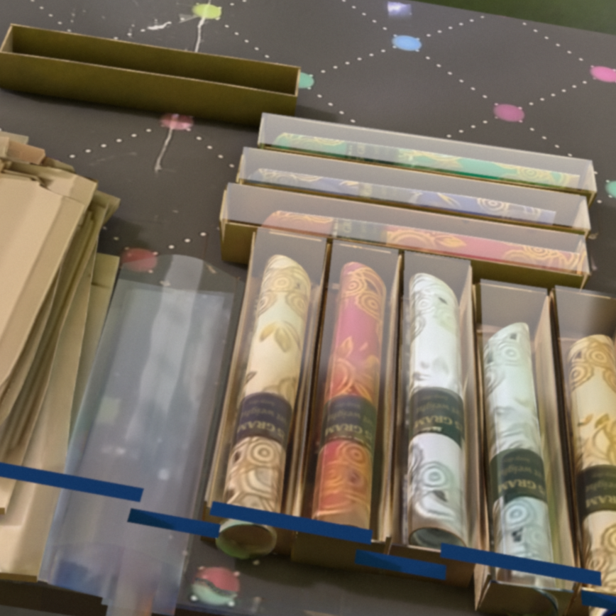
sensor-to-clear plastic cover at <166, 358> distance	46.8 centimeters
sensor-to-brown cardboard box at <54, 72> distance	59.4 centimeters
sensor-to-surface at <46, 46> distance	61.2 centimeters
